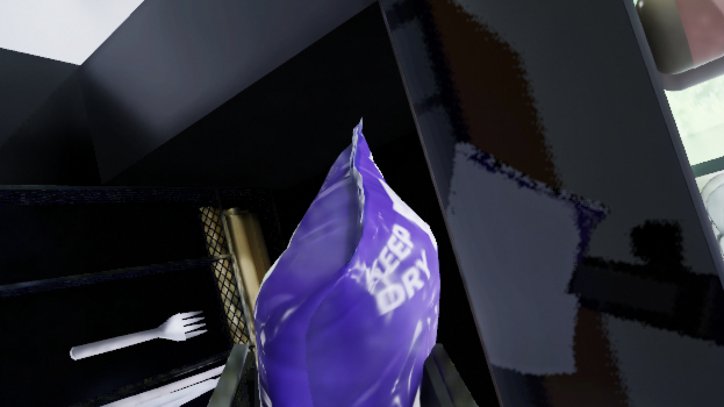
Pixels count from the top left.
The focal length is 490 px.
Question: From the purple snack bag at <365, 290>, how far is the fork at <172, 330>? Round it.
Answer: 15 in.

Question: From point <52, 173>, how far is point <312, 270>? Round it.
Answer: 15 in.

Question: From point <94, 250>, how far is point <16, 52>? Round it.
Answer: 7 in.

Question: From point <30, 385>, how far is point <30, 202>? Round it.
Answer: 5 in.

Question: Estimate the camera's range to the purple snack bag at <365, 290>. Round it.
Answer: 4 in.

